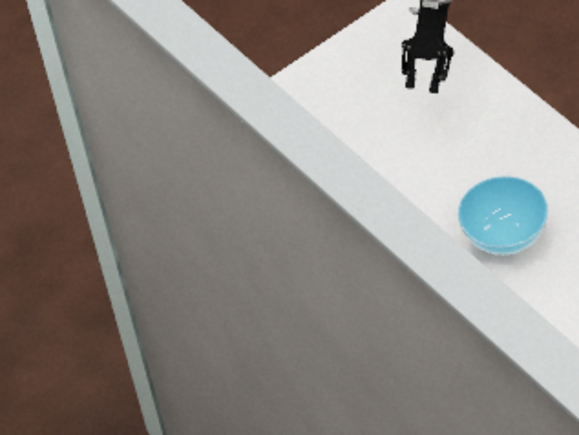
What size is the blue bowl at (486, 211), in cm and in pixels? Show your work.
Physical span ≈ 14.5 cm
Edge pixels: (458, 214), (547, 214)
Span in the image = 547 - 458 = 89 px
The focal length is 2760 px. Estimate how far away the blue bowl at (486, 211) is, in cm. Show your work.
Depth = focal length * physical span / span in the image = 2760 * 14.5 / 89 = 449.7 cm
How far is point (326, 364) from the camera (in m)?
4.174
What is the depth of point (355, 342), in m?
4.012
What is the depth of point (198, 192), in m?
4.215
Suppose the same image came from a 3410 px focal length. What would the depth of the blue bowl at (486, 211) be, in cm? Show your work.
Depth = focal length * physical span / span in the image = 3410 * 14.5 / 89 = 555.6 cm
